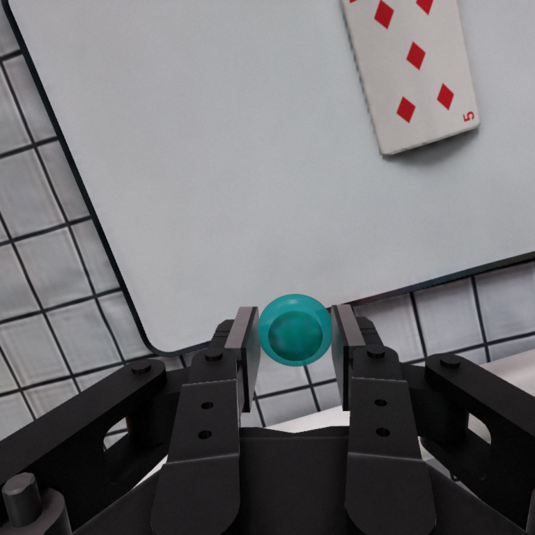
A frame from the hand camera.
how much to move the arm left or right and up or down so it lines up with the playing card at x=427, y=85
In inches, please. Right 2.7 inches, up 3.9 inches.
How far in the gripper's pointing direction does the playing card at x=427, y=85 lie beyond the fingertips (inches)? 3.5 inches.
